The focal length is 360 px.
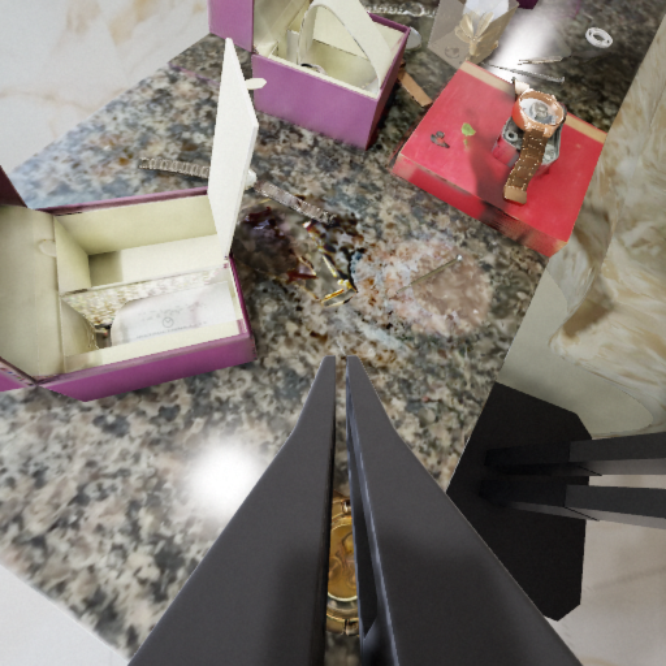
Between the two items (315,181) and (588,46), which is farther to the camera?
(588,46)

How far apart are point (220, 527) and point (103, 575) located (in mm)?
63

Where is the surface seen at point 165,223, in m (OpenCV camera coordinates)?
(-0.116, -0.076, 0.251)

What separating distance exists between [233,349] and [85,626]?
0.161 meters

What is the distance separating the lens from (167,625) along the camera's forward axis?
0.040 meters

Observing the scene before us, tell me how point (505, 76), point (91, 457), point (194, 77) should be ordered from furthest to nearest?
point (505, 76), point (194, 77), point (91, 457)

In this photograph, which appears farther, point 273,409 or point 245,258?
point 245,258

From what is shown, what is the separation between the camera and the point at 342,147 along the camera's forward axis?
1.090ft

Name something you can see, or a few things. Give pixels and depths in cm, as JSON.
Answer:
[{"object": "red flat box", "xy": [471, 160], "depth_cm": 31.8}, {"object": "purple watch box", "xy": [46, 307], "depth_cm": 19.4}, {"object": "rose gold link watch", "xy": [537, 108], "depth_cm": 30.8}]

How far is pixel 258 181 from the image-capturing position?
298mm

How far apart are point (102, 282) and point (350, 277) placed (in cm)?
17.7

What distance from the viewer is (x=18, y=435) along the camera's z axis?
8.44 inches

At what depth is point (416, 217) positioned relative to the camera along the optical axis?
0.315 m

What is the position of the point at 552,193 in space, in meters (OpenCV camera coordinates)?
(0.192, -0.122, 0.317)

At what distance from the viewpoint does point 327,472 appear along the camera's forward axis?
6.1 cm

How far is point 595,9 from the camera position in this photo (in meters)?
0.484

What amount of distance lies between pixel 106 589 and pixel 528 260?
0.374 meters

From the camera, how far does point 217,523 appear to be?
0.212 metres
